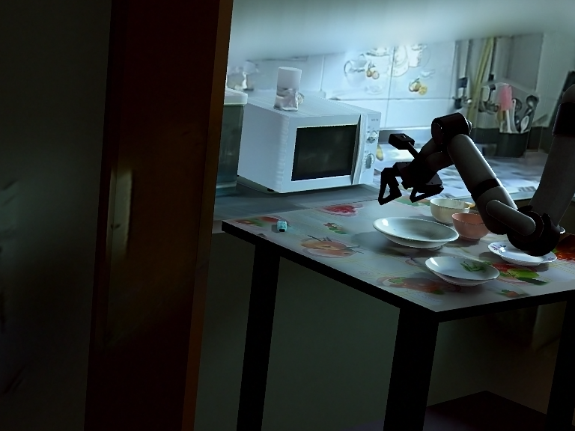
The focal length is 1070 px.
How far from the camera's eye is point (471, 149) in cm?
210.7

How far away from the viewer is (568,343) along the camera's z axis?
8.322 feet

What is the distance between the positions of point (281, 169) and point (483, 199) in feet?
3.217

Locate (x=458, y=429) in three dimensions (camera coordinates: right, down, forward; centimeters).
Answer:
(55.8, 70.0, 346.2)

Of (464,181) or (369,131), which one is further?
(369,131)

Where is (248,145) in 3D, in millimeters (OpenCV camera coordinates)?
(-111, -201, 3067)

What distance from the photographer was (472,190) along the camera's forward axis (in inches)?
82.09

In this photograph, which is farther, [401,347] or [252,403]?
[401,347]

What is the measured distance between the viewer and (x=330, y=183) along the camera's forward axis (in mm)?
3090

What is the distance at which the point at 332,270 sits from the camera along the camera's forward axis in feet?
7.615

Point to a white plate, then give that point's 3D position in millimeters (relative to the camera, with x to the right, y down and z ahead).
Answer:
[471,274], at (407, 132, 2350)

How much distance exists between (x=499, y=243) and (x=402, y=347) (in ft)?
1.797

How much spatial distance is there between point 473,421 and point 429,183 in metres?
1.516

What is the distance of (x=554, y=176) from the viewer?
198.5cm

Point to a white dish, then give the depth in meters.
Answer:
(415, 227), 2.661 meters

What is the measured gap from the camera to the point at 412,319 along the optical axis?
7.198 feet

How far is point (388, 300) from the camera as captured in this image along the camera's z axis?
7.214ft

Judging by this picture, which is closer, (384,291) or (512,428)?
(384,291)

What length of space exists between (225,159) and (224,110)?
137 mm

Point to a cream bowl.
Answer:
(446, 208)
